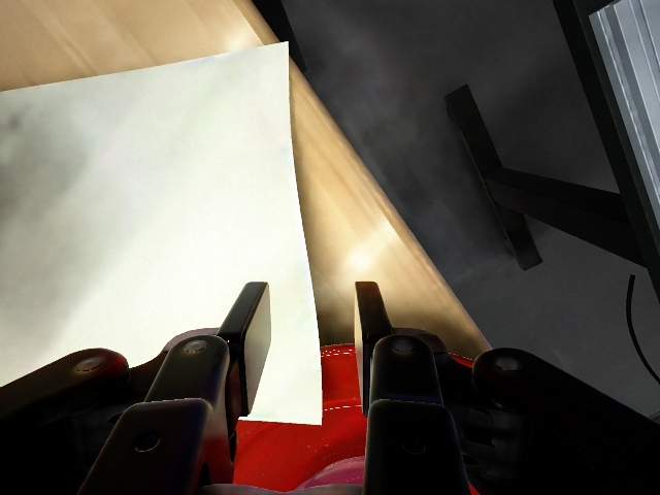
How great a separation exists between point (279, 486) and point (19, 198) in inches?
7.91

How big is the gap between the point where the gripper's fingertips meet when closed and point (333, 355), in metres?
0.058

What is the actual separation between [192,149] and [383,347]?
0.434ft

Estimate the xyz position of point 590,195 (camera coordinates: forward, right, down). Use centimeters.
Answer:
(66.1, 44.7, -8.9)

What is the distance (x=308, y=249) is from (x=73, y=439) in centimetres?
12.4

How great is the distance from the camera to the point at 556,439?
69mm

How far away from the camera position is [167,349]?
0.087m

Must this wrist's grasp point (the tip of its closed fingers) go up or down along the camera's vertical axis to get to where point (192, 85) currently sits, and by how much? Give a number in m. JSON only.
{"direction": "up", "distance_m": 0.088}

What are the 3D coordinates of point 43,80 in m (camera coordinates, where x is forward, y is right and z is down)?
(0.162, -0.120, -0.070)

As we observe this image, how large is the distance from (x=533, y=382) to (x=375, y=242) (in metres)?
0.120

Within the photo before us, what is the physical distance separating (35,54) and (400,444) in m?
0.200

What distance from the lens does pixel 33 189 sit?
0.565ft

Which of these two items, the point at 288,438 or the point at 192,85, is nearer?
the point at 192,85

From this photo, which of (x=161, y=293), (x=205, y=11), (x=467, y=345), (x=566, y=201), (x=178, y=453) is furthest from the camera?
(x=566, y=201)

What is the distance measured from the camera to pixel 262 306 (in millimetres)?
109

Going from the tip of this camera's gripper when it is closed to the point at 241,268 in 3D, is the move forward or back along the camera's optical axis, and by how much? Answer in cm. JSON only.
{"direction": "forward", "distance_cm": 4.7}

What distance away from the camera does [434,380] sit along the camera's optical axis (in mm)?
67

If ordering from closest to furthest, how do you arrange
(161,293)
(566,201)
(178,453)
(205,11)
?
(178,453), (205,11), (161,293), (566,201)

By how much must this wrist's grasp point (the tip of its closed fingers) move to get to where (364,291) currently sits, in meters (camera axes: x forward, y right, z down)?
(-0.014, 0.016, -0.007)

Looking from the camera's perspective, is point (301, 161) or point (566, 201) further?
point (566, 201)

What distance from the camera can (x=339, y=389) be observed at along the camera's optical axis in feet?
0.613

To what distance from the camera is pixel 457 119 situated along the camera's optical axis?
1007 mm

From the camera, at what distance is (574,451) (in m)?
0.066

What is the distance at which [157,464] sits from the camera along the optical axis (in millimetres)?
44

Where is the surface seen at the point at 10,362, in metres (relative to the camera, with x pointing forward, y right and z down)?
(0.197, -0.164, 0.059)

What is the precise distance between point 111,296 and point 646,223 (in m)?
0.400

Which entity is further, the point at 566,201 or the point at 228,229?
the point at 566,201
